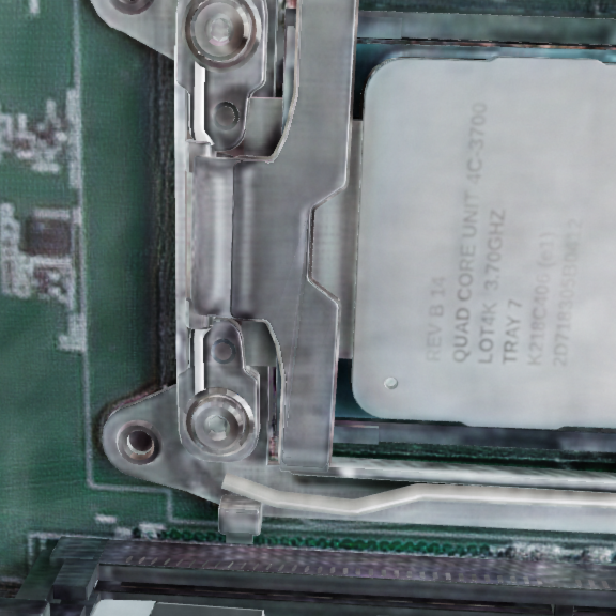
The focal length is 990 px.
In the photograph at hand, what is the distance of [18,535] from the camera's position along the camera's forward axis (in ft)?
0.444

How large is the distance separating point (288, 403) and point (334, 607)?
0.096 feet

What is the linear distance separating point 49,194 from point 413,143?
0.045 m

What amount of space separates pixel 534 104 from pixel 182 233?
0.043 metres

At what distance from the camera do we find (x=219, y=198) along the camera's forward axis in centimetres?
11.4

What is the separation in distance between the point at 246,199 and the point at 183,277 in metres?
0.013

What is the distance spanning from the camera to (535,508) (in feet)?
0.424

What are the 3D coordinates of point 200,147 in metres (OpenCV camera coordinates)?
(-0.012, -0.019, 0.114)

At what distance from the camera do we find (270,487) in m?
0.130

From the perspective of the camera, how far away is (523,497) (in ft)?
0.412

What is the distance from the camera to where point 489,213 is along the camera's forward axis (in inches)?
4.46

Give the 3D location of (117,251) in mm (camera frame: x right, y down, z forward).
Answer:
(-24, -7, 124)

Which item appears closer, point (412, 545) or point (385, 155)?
point (385, 155)

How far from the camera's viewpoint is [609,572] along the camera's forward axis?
132 millimetres

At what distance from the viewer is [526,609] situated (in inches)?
5.11
